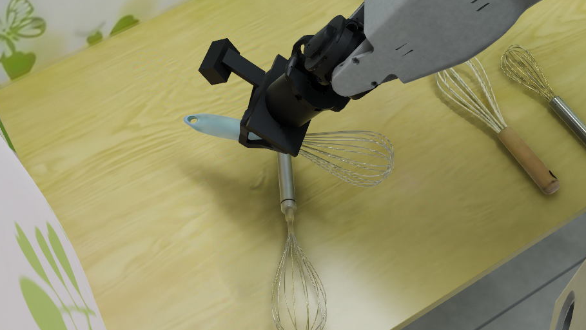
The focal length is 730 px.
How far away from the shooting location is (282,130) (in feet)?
2.61

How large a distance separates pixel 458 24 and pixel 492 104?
0.36 m

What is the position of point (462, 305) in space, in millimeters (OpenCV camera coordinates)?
(378, 313, 1633)

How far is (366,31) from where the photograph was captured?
25.37 inches

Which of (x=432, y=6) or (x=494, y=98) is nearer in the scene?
(x=432, y=6)

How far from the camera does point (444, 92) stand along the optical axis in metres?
1.01

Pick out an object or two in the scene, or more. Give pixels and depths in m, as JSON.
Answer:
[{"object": "large steel whisk", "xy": [289, 186], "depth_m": 0.932}, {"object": "blue handled whisk", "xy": [386, 173], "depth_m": 0.829}, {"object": "small steel whisk", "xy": [570, 116], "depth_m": 0.972}, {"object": "wooden handled whisk", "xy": [530, 163], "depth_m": 0.934}]

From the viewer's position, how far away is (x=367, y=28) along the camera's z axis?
644mm

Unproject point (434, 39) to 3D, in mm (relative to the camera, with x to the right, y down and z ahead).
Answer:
(124, -110, 640)

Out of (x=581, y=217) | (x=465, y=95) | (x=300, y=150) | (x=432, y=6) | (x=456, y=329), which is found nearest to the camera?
(x=432, y=6)

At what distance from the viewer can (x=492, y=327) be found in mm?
1605

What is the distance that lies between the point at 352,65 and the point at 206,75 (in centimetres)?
18.4

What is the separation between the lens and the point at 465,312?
1.62 m

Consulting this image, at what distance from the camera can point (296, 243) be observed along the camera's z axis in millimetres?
894

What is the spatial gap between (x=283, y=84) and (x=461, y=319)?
102.8 cm

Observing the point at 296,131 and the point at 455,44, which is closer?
the point at 455,44

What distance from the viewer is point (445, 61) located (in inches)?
25.70

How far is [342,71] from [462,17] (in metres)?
0.12
